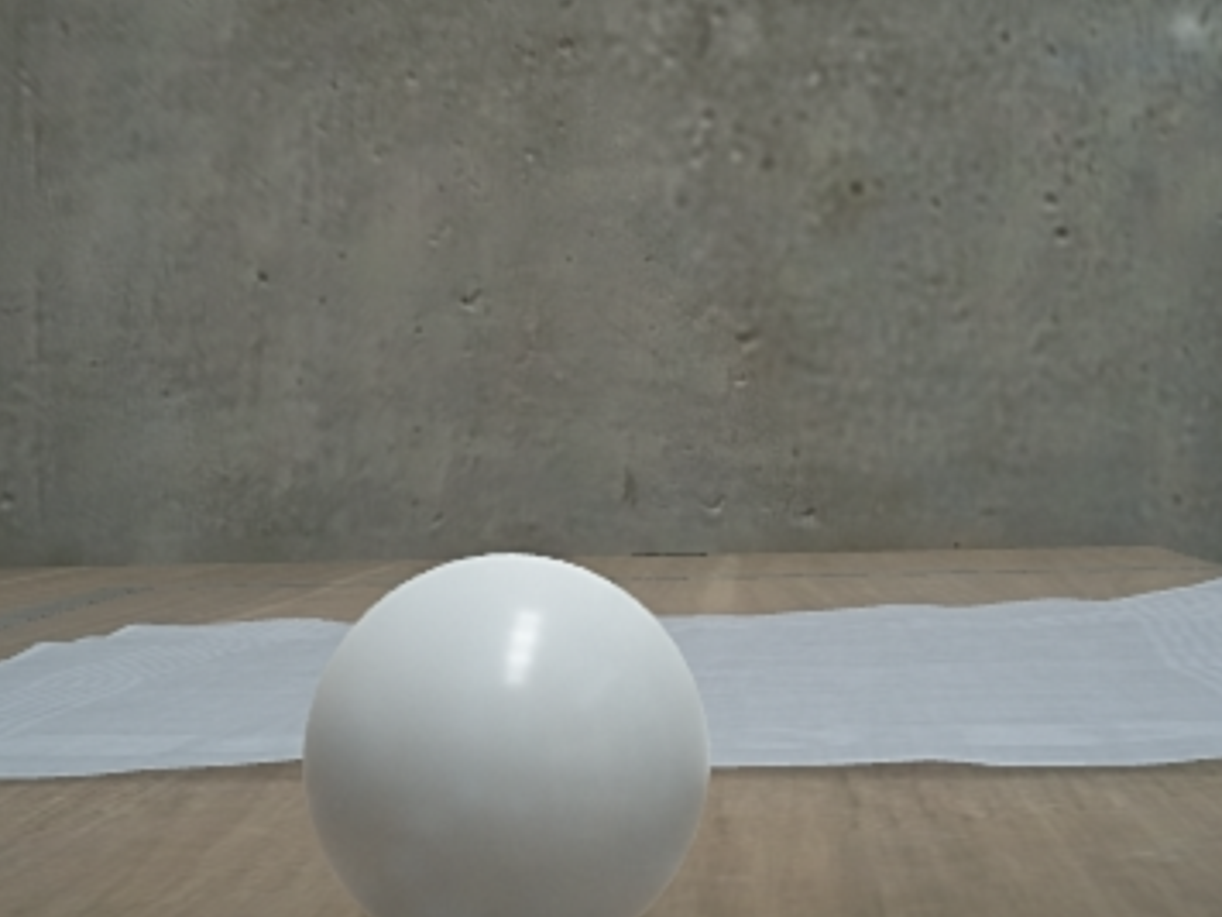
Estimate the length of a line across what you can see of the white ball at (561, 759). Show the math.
Physical size ≈ 4.5 cm
Endpoints: (302, 759), (709, 759)
Size in pixels = 709 − 302 = 407 px
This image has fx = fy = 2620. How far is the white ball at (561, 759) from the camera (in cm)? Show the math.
Depth = focal length × physical size ÷ size in pixels = 2620 × 4.5 ÷ 407 = 29.0 cm
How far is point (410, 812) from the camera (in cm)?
27.6
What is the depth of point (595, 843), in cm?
27.8
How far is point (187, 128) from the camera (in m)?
1.393
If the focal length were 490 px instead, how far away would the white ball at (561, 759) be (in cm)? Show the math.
Depth = focal length × physical size ÷ size in pixels = 490 × 4.5 ÷ 407 = 5.4 cm
